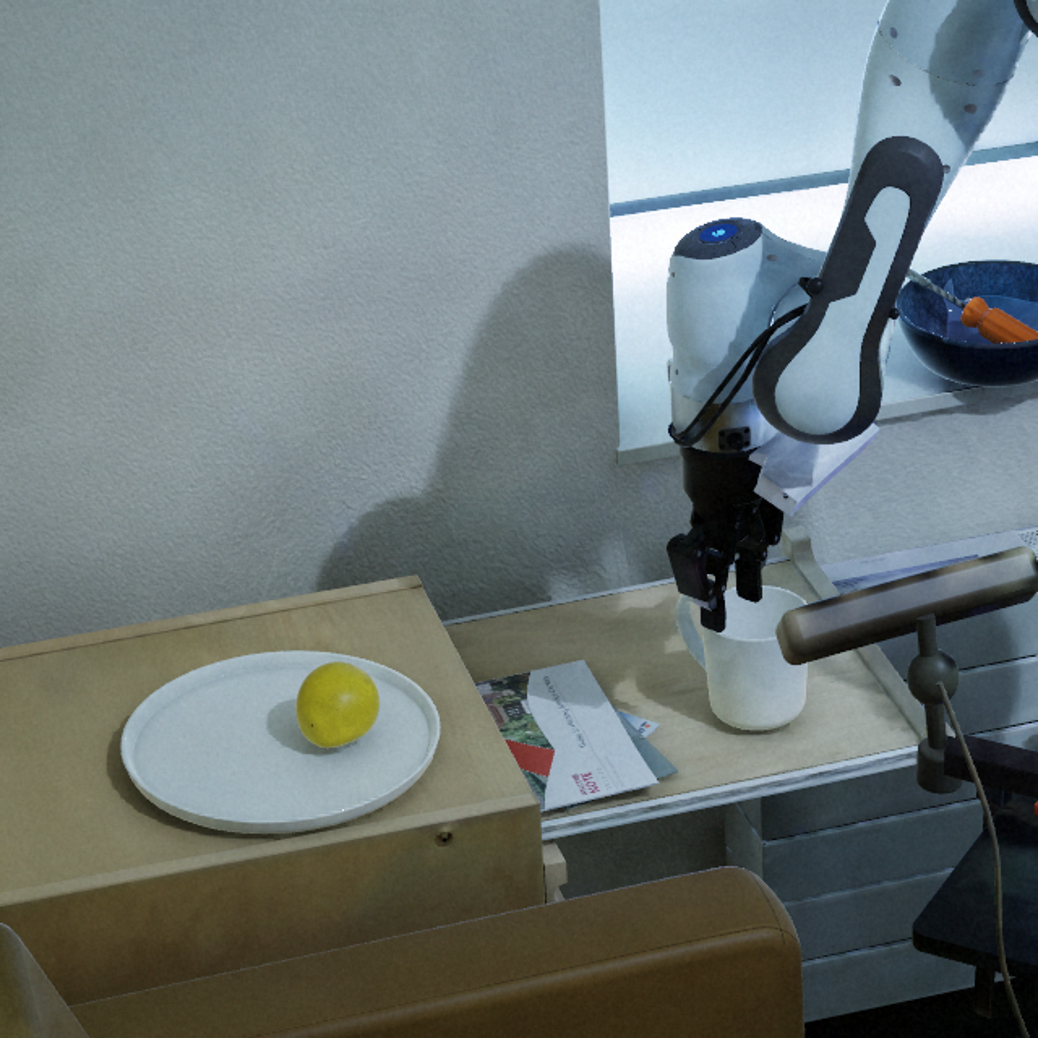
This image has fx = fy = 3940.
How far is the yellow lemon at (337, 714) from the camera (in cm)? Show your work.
Real span ≈ 7.1 cm
Endpoints: (337, 661), (337, 745)
Apparent span = 745 − 661 = 84 px
Distance = focal length × real span / apparent span = 3940 × 7.1 / 84 = 333.0 cm
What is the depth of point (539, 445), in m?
3.596
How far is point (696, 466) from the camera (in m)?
3.153
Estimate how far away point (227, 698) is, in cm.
332.6
